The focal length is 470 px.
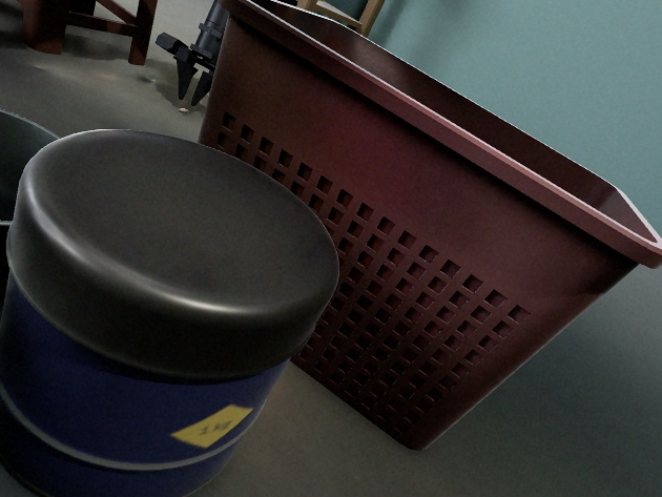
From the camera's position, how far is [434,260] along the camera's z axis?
1.329ft

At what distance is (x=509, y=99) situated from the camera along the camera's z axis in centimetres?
220.5

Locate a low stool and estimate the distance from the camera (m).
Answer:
[46,19], 0.846 m

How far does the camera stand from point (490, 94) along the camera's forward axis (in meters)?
2.245

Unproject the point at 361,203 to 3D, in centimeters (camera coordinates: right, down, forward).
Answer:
(2.8, -4.0, 41.7)

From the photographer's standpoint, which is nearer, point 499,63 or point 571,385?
point 571,385

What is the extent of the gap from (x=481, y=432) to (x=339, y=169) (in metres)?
0.374

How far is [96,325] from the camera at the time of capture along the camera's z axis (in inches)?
9.08

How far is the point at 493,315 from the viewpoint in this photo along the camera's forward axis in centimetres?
40.0

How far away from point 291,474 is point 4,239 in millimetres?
313

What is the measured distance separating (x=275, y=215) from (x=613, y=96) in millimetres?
2148

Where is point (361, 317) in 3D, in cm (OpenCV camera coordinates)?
(3.0, 6.7, 45.7)

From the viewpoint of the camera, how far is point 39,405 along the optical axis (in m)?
0.272

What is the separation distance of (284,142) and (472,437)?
0.401 m

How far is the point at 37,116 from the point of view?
2.251 feet

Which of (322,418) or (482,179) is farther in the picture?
(322,418)

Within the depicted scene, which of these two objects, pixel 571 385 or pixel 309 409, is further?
pixel 571 385

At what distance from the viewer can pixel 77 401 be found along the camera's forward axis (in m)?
0.261
